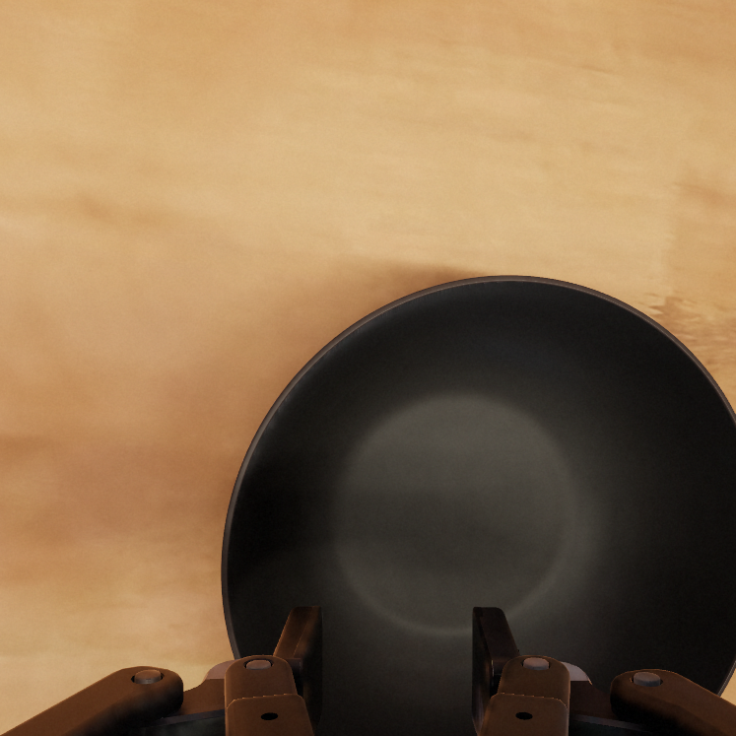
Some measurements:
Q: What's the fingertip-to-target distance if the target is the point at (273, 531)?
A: From the fingertips, the distance to the point at (273, 531) comes to 0.096 m.
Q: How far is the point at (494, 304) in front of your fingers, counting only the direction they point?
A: For the fingertips to be even with the point at (494, 304), the arm must advance 0.081 m.
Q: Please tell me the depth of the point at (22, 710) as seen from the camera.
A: The z-distance from the camera to the point at (22, 710) is 0.291 m.
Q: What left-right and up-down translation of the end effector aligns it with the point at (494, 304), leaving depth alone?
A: To point right at the point at (494, 304), I need to shift 0.032 m to the right and 0.084 m up.
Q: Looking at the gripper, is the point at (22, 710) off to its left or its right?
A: The lateral correction needed for the point at (22, 710) is to the left.
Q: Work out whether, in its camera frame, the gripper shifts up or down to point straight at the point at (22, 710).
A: Seen from the hand camera, aiming at the point at (22, 710) calls for a shift down.
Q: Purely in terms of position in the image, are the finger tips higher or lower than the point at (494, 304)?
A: The finger tips are lower in the image.
